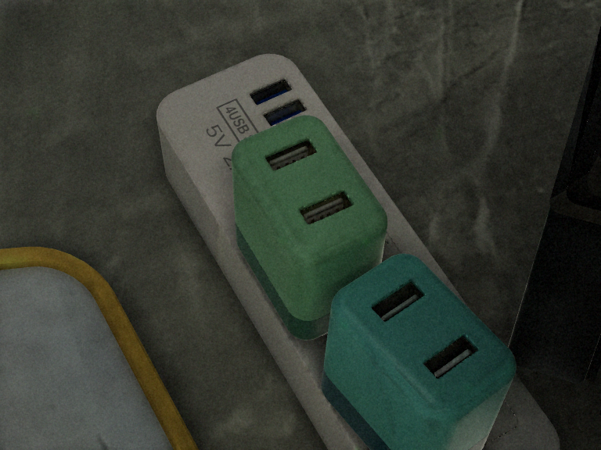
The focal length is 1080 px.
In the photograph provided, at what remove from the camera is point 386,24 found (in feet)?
1.296

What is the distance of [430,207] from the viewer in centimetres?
35.4

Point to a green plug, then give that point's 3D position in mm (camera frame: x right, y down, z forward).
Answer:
(286, 220), at (-3, -1, 260)

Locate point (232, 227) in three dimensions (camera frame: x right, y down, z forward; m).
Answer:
(-0.020, 0.001, 0.314)

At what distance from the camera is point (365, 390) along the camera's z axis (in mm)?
256

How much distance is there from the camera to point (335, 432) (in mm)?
293

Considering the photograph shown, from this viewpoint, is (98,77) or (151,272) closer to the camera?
(151,272)

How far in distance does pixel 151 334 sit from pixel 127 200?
0.050 meters

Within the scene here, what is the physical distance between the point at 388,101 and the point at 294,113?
52 mm

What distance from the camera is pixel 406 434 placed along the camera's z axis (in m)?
0.249

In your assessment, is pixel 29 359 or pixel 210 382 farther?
pixel 210 382

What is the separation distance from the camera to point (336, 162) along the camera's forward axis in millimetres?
270

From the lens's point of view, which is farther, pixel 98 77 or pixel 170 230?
pixel 98 77

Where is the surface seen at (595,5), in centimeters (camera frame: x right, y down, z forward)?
(10.9, -8.1, 39.9)

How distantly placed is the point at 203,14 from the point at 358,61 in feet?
0.198

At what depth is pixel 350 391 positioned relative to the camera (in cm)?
26.4

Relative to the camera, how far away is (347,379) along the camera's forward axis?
262mm

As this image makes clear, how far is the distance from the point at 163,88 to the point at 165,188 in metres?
0.042

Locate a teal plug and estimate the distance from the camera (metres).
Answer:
[430,371], 0.239 metres
